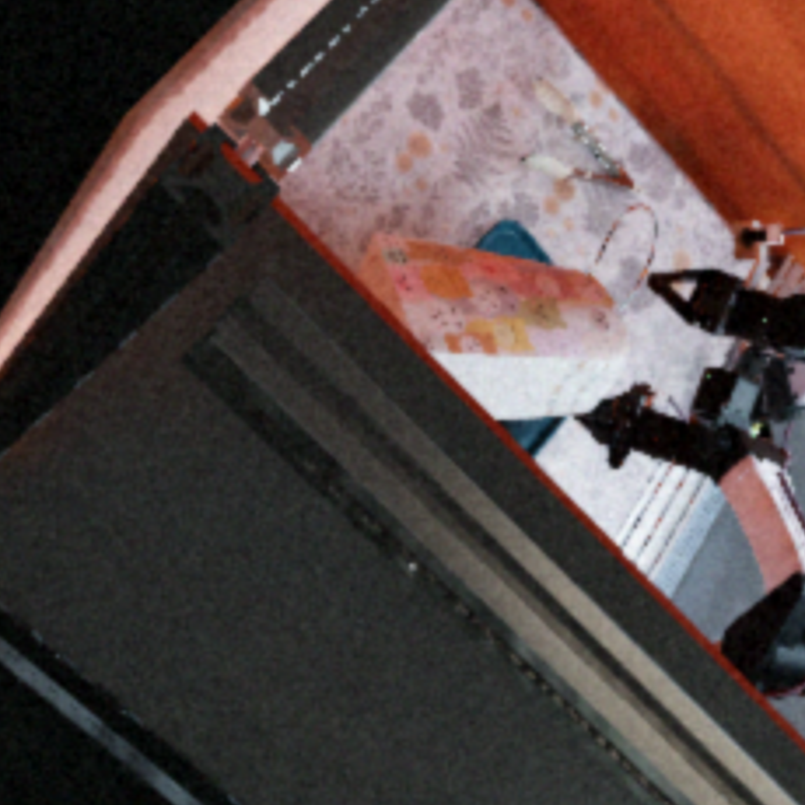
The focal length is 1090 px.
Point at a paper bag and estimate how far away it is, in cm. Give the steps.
Position in the image: (491, 323)
Opposite edges: (508, 256), (527, 419)
Size in pixels = √((527 − 508)² + (419 − 256)²) = 164 px
True size ≈ 20.8 cm
Depth = focal length × true size ÷ size in pixels = 1090 × 20.8 ÷ 164 = 138.2 cm
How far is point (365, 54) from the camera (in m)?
0.374
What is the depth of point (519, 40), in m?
1.653
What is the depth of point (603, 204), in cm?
167.5
